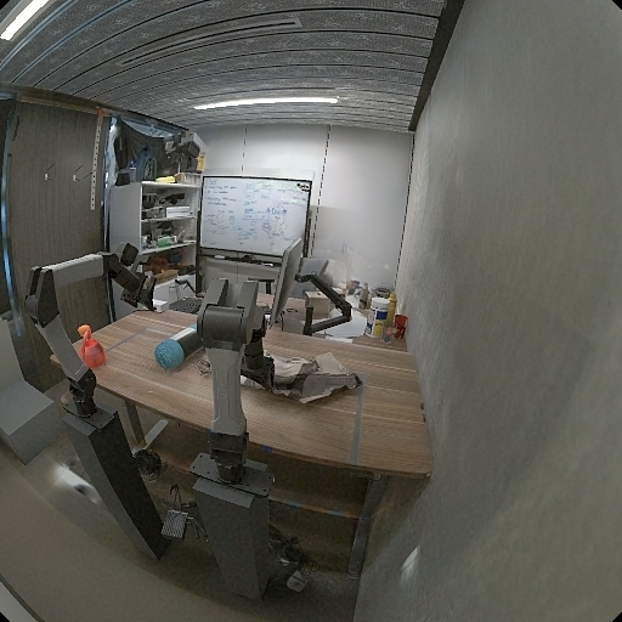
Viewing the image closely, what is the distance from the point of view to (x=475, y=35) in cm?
57.1

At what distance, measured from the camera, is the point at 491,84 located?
532mm

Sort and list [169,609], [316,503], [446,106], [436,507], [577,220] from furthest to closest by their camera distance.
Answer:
[316,503]
[446,106]
[169,609]
[436,507]
[577,220]

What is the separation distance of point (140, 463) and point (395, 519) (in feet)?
4.57

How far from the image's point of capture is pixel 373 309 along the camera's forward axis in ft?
5.29

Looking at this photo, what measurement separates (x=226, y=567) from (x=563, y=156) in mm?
1368

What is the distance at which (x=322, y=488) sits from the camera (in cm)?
151.1

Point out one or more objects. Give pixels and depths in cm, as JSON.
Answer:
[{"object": "scarf", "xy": [294, 380], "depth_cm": 91.3}, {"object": "red watering can", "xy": [89, 355], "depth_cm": 88.9}, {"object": "white wipes canister", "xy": [374, 331], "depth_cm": 162.1}, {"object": "teal yarn", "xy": [165, 349], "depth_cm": 97.0}]

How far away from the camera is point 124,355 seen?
3.416 ft

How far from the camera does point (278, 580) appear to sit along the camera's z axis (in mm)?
932

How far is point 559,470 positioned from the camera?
0.23 m

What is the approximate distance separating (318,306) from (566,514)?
1765mm

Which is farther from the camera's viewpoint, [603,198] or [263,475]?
[263,475]

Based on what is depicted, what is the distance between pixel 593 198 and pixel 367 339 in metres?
1.41

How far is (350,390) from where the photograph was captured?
3.328ft

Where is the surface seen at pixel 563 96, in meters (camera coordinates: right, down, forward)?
(0.387, -0.329, 0.252)

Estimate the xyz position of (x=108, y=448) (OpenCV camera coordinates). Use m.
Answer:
(-0.621, 0.423, 0.699)

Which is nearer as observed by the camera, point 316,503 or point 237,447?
point 237,447
